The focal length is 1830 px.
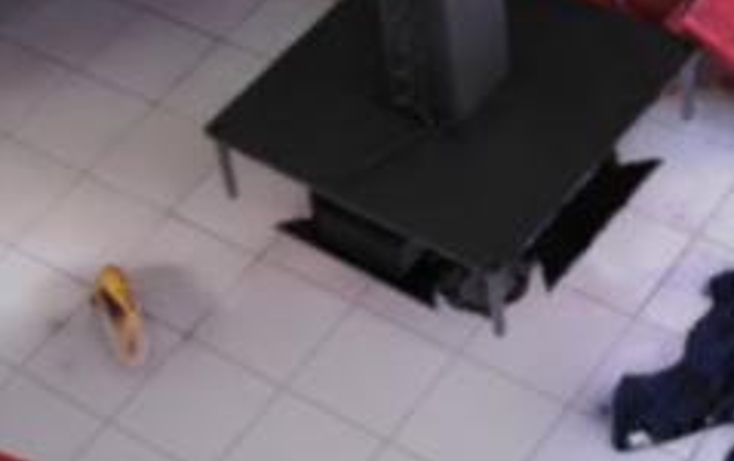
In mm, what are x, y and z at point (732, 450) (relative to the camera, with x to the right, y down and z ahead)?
(532, 320, 2734)

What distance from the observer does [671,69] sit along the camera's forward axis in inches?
113.41

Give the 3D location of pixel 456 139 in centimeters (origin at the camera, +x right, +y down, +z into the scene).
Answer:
(13.6, -13.9, 283.0)

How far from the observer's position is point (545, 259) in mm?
2852

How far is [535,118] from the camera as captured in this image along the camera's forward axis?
2842mm

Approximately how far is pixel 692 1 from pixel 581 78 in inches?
14.61

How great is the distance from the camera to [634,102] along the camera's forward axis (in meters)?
2.840

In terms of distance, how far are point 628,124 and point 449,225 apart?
329mm

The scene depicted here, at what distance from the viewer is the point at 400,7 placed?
266.0 cm

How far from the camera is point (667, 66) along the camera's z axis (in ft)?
9.468

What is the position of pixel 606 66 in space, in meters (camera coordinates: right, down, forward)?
(0.375, -0.258, 2.901)

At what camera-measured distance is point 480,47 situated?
9.140 ft

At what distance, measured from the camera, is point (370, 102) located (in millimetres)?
2906

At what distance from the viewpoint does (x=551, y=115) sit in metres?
2.843

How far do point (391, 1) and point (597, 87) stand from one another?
1.208 ft
